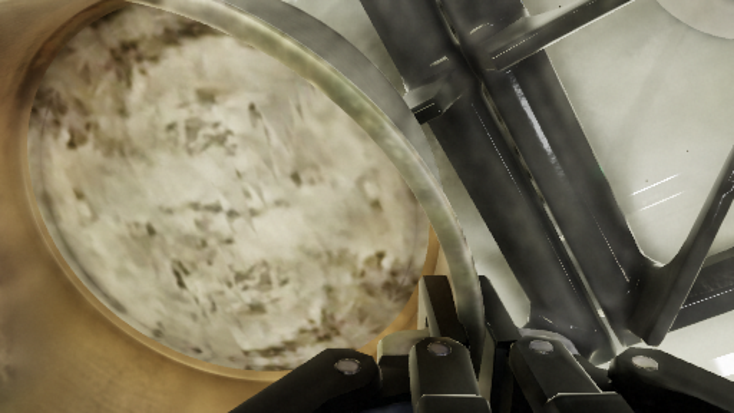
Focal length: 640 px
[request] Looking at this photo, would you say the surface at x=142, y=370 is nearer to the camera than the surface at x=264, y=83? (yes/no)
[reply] No
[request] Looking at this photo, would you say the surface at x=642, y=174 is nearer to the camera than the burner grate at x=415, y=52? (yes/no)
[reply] No
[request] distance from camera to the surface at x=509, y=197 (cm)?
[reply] 22.4 cm
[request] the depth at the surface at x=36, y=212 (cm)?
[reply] 21.2 cm
